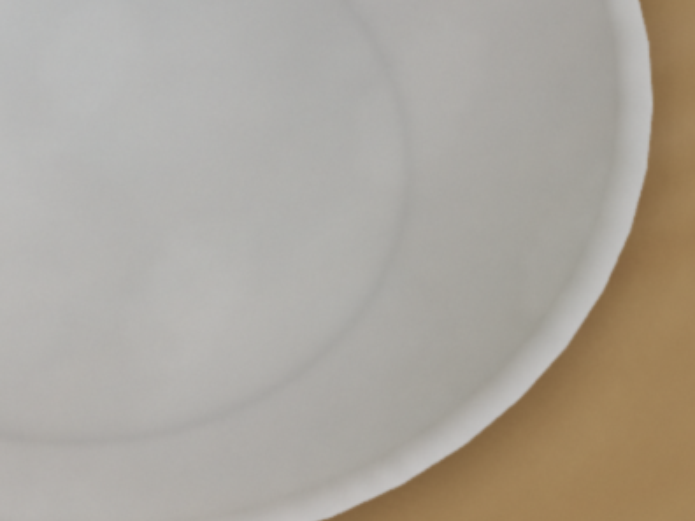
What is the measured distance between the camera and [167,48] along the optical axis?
48.0 cm

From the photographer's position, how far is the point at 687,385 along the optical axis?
472 mm

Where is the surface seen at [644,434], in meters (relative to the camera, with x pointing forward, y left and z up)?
(0.469, -0.025, -0.015)

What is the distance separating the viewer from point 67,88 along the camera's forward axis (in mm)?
477

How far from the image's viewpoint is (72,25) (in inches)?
18.90

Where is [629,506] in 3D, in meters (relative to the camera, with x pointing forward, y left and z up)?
(0.465, -0.023, -0.020)

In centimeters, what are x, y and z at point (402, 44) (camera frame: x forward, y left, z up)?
(48.0, -0.5, 1.9)

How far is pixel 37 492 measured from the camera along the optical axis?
0.446m

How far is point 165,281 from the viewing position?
0.468 metres

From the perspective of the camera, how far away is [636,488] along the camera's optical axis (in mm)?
466

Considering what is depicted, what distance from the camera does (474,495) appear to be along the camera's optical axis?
46.4 centimetres

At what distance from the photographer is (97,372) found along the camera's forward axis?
462mm
